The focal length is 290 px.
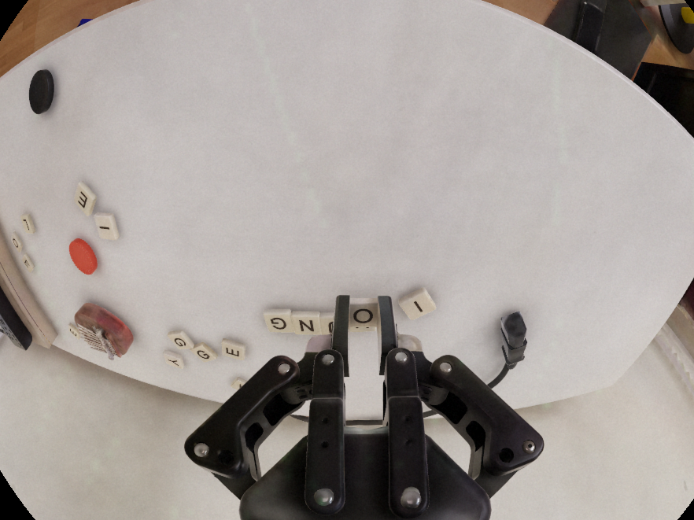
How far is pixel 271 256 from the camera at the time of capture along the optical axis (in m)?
0.165

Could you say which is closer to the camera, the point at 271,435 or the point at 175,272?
the point at 175,272

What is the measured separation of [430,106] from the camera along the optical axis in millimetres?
117

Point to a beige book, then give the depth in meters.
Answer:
[46,336], 0.217 meters

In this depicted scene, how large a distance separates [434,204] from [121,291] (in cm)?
24.5

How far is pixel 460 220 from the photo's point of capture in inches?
5.88

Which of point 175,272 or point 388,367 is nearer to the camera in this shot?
point 388,367

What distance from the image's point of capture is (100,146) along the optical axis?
123mm

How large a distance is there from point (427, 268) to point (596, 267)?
0.148m

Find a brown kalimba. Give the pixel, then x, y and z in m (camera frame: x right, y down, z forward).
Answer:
[98,329], at (-0.223, 0.063, 0.184)

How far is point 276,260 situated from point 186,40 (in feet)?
0.440

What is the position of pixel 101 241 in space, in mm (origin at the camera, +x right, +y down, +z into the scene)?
(-185, -13, 161)

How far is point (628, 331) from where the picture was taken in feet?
0.708

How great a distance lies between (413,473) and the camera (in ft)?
0.226

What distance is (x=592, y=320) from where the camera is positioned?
199 mm

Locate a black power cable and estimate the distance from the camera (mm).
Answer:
(511,325), 180 mm

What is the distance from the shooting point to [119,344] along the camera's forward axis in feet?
0.651

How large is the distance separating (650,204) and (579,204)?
91 mm

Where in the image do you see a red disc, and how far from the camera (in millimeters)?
[83, 248], 157 millimeters

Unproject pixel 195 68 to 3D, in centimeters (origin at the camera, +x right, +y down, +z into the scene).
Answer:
(-7.5, -9.3, 10.5)

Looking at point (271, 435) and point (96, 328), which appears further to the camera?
point (271, 435)
